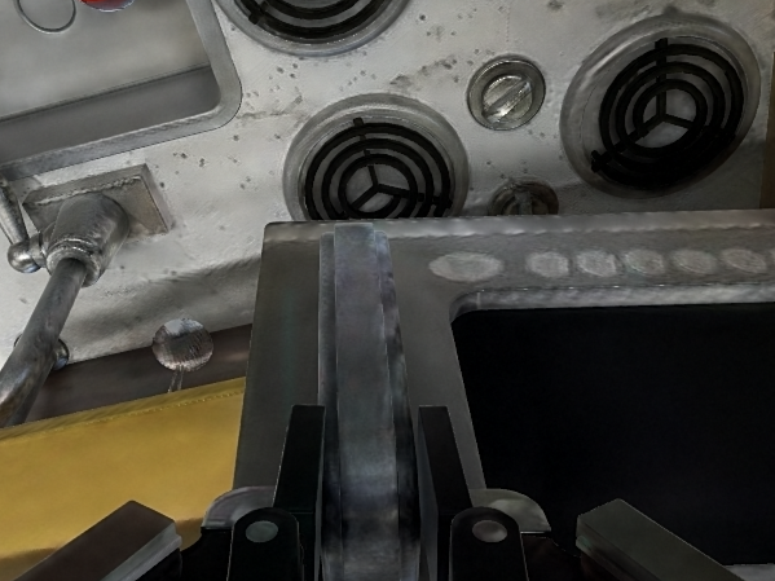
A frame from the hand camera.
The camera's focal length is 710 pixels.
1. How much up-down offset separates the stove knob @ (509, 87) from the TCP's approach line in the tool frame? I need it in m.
up by 0.045
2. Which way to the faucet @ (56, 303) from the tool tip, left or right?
left
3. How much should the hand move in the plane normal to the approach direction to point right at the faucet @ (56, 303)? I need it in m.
left by 0.181, down by 0.072
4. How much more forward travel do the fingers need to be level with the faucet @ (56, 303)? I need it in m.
0.259
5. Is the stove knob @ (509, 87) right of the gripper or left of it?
right
